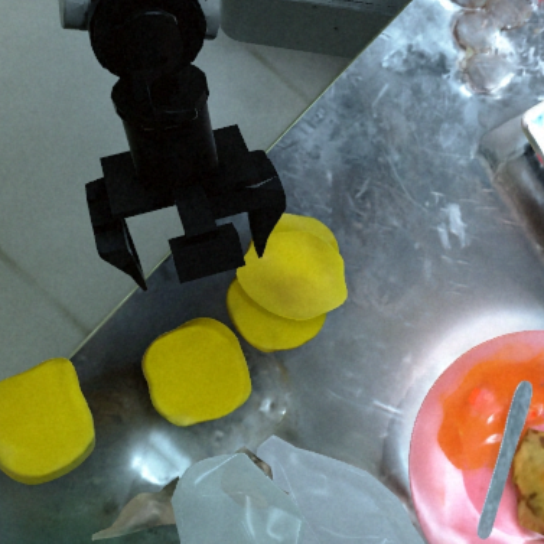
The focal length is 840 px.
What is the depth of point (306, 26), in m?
1.452
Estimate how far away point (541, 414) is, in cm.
71.2
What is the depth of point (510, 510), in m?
0.699
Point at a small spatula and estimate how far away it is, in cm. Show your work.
Position in the image: (499, 478)
Endpoints: (481, 539), (527, 380)
Span in pixels = √((527 − 481)² + (539 − 380)²) = 166 px
Real span ≈ 13.5 cm
Distance = focal length × real span ÷ span in pixels = 840 × 13.5 ÷ 166 = 68.3 cm
